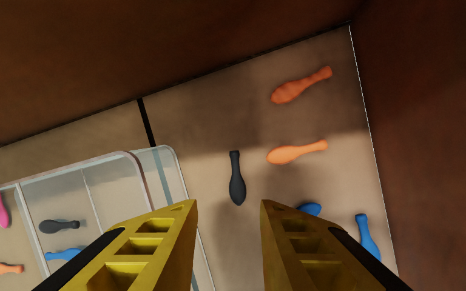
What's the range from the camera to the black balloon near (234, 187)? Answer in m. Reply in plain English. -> Estimated at 0.155 m.
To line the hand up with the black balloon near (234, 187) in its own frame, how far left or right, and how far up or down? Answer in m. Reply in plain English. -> Shift 0.003 m right and 0.031 m down.
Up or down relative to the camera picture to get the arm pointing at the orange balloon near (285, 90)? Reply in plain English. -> It's up.
